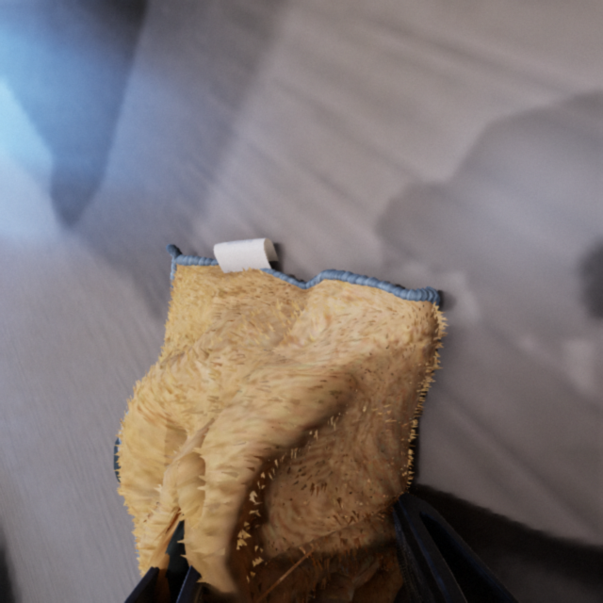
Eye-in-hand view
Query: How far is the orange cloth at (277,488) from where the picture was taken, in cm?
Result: Close to 7.1 cm.
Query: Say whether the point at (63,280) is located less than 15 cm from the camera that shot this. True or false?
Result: False.
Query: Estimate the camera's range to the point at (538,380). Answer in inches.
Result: Depth: 3.0 in.
